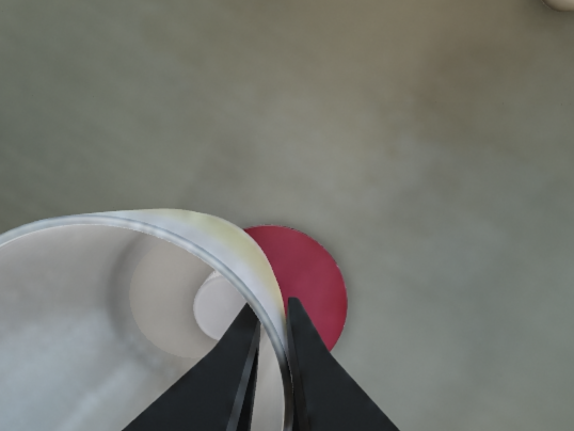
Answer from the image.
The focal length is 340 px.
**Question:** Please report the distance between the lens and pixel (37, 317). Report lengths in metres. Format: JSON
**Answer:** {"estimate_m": 0.118}

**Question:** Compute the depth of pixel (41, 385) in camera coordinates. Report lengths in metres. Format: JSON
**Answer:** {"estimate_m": 0.116}

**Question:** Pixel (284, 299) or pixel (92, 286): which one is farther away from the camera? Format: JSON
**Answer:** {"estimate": "pixel (284, 299)"}

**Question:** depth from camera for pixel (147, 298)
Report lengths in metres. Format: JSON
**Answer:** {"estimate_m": 0.160}

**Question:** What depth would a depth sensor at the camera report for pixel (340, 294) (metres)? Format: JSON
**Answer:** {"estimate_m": 0.191}

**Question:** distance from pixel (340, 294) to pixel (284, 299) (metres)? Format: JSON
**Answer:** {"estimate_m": 0.032}

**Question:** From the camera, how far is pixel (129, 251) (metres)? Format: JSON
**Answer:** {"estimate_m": 0.157}

